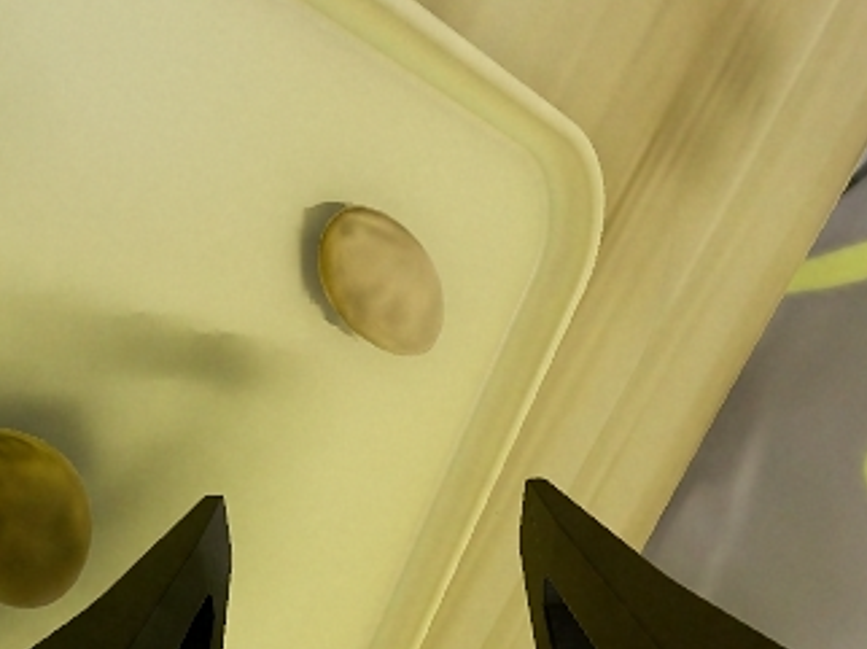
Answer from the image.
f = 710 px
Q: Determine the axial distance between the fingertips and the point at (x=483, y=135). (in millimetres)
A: 88 mm
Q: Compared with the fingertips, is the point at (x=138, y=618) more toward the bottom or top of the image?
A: bottom
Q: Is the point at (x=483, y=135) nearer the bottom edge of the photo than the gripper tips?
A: no
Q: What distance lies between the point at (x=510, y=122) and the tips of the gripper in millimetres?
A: 102 mm
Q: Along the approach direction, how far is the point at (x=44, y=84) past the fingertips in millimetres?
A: 32 mm
